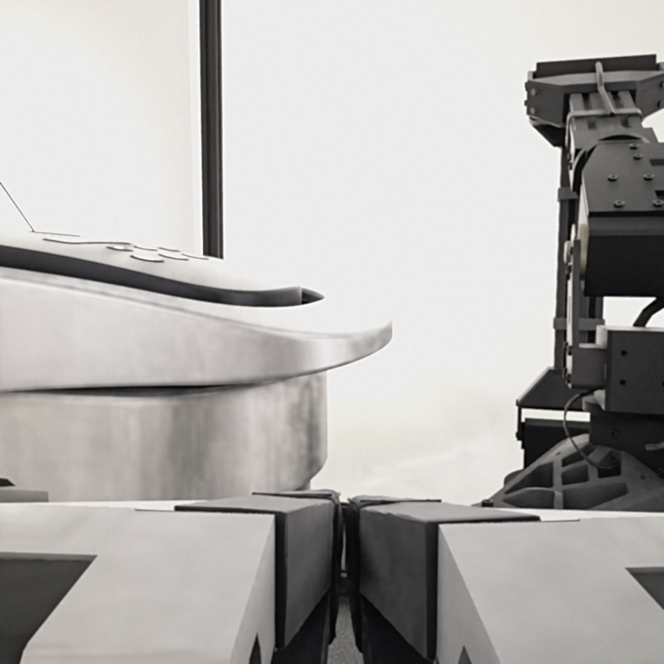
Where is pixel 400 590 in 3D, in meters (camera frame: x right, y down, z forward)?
(0.007, 0.026, 0.071)

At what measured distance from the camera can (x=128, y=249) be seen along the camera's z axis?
20.6cm

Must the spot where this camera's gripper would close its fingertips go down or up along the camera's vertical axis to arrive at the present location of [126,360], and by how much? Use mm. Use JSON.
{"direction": "up", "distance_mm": 27}

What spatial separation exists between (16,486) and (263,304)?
3.06 inches

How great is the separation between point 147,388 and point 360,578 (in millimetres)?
92

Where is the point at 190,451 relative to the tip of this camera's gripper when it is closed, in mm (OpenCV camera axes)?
(-37, -4, 35)

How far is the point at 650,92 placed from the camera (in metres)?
0.505

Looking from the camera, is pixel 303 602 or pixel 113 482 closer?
pixel 303 602

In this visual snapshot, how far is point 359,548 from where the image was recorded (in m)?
0.107

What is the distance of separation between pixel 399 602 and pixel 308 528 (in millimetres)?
12

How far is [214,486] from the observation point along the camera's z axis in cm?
17.3

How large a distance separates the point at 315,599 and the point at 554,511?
0.031 m

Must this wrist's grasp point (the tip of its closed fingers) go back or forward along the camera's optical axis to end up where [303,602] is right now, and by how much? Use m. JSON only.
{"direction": "back", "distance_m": 0.062}

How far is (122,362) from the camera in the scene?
6.45 inches

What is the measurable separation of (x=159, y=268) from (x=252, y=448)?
0.054m

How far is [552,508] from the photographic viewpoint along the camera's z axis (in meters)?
0.299

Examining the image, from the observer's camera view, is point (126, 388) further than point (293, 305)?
No

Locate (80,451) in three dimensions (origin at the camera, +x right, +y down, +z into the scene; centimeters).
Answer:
(-6.2, 2.9, 17.1)

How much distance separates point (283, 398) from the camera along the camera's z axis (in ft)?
0.607

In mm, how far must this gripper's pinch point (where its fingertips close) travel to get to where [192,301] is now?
64

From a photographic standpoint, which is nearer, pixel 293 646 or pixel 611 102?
pixel 293 646

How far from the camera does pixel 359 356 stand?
17.6 centimetres

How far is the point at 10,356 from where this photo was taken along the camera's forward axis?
16.9cm

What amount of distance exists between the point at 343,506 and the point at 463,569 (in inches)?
30.89

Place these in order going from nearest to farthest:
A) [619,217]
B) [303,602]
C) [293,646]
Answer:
[303,602] < [293,646] < [619,217]

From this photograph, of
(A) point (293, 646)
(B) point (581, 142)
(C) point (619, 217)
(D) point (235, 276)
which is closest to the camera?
(A) point (293, 646)

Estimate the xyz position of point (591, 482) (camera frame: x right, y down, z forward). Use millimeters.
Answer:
(110, 64, 296)
